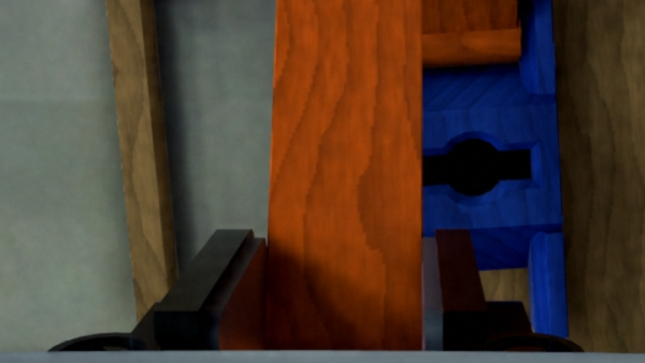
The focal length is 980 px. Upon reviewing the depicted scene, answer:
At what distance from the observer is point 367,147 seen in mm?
154

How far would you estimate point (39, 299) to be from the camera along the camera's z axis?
0.274 m

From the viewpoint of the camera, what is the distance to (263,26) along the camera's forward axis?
258 millimetres

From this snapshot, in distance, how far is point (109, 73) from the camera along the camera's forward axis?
0.263 m

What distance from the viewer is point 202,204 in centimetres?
26.7

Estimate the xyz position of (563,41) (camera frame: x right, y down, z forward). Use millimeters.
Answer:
(61, -36, 244)

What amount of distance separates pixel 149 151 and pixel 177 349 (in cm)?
14.9

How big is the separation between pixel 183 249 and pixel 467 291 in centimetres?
16.3

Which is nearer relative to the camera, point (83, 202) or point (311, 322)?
point (311, 322)

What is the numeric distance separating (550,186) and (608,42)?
0.041 meters

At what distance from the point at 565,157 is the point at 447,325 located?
5.85 inches

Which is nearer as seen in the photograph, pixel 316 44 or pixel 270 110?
pixel 316 44

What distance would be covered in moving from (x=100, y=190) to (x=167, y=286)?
0.104 feet

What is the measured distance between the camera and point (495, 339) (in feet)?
0.352

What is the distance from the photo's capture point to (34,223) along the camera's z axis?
0.271 m

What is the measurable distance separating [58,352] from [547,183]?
0.173 meters

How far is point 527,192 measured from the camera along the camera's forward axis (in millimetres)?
236

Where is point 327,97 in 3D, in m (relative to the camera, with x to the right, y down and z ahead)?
(0.001, -0.013, 0.156)

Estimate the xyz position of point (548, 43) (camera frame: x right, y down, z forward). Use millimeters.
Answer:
(54, -33, 230)

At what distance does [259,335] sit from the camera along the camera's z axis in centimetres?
14.4
